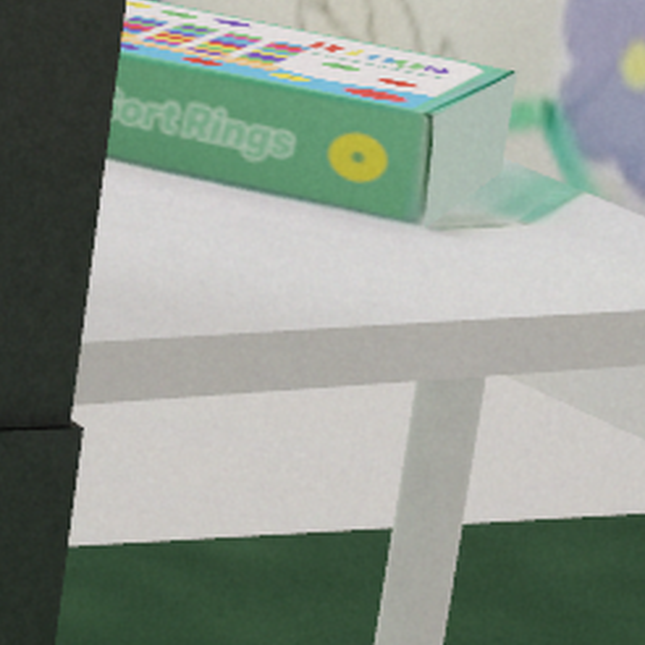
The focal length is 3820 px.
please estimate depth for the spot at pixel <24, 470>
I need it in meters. 0.95
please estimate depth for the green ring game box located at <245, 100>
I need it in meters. 1.69
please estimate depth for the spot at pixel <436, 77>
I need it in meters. 1.75
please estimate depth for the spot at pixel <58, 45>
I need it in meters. 0.92
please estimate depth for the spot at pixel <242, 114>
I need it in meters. 1.69
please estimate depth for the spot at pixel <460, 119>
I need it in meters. 1.71
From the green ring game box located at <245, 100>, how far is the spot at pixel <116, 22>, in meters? 0.77
